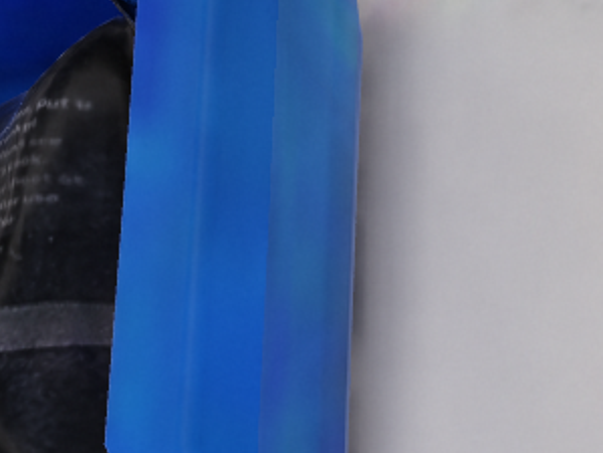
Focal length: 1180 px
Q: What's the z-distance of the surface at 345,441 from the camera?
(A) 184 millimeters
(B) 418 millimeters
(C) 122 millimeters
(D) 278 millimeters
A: A
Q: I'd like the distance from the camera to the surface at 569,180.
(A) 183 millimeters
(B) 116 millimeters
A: A
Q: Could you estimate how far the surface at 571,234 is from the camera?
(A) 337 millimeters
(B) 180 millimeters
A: B
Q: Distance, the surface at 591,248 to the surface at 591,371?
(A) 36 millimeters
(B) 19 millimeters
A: B
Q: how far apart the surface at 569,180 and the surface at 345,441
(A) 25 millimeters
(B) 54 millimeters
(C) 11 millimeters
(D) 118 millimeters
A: B
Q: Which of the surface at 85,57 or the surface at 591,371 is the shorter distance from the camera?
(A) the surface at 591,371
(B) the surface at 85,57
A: A
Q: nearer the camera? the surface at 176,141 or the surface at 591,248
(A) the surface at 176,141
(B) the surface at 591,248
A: A
